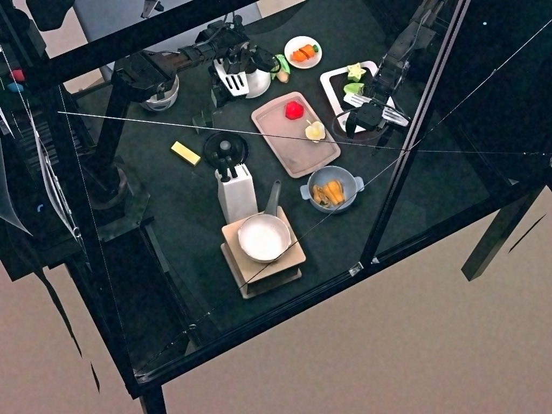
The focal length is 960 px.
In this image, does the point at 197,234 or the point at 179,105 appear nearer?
the point at 197,234

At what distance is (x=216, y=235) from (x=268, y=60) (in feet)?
1.439

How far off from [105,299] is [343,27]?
126.3 cm

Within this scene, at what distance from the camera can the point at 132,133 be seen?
2391 mm

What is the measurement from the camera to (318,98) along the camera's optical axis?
2467 millimetres

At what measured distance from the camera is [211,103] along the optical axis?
2.441 m

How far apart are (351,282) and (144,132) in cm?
64.0

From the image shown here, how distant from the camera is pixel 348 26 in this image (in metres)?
2.567

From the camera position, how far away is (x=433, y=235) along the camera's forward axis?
2.321 metres

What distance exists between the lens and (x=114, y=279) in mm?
2228

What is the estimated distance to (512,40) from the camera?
2.437 metres

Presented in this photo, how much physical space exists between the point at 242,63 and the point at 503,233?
3.176 feet

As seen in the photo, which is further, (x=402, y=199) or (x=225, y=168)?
(x=402, y=199)

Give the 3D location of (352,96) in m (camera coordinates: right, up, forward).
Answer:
(0.169, 0.242, 2.095)

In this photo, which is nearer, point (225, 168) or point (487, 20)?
point (225, 168)

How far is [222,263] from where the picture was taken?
226.0 cm

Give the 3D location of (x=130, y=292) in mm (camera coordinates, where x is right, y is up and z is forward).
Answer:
(-338, -198, 2217)
